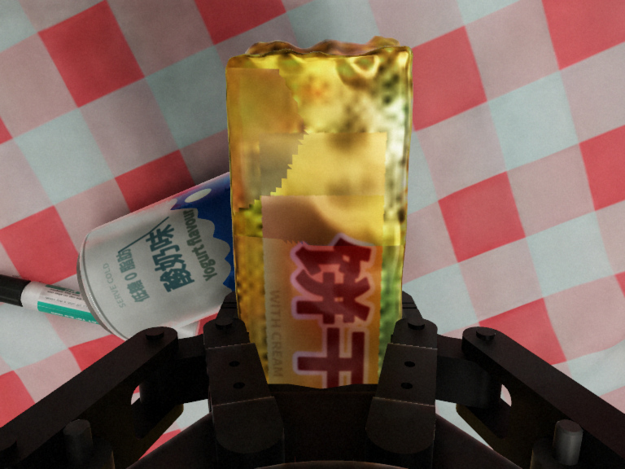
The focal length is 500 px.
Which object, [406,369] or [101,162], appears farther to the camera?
[101,162]

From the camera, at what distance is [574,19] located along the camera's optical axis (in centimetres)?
25.3

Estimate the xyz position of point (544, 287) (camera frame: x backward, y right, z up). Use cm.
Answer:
(-29.5, 13.8, -3.1)

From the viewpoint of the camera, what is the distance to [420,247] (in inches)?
11.22

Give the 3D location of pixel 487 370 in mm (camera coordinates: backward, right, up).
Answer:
(-128, 45, -35)

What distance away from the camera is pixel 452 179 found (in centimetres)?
27.3

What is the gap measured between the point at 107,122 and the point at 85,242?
6.8 cm

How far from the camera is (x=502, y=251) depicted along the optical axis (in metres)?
0.29

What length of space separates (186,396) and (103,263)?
0.12 m

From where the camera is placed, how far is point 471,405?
13.7 cm

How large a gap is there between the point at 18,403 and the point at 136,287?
0.16 m

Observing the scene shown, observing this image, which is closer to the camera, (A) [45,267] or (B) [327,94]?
(B) [327,94]

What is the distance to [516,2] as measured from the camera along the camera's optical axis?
25.0 cm

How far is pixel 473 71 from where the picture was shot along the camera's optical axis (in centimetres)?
25.8

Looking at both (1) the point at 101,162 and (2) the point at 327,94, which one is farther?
(1) the point at 101,162

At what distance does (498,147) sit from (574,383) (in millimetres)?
179

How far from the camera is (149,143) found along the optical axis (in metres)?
0.27
